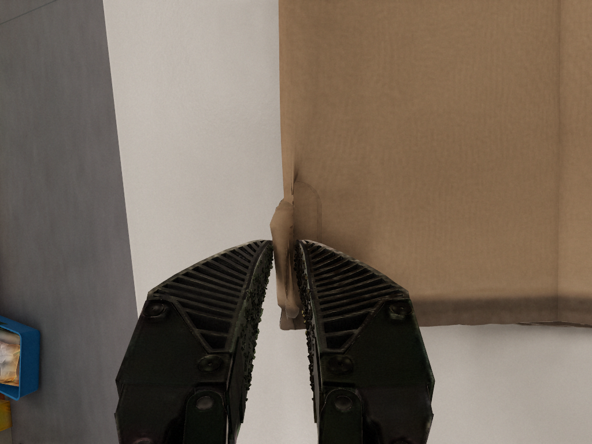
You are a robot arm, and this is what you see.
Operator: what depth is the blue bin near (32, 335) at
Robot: It's 65.2 inches away.
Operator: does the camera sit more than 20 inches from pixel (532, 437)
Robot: no
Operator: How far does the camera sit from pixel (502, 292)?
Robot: Around 7.9 inches.
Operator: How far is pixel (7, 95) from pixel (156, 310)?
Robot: That's roughly 72.5 inches.
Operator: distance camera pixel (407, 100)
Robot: Around 7.5 inches.
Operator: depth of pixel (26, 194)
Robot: Depth: 66.4 inches.
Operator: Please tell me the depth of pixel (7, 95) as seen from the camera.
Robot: Depth: 67.1 inches.
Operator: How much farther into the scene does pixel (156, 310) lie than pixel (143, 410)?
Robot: Around 1.1 inches deeper.
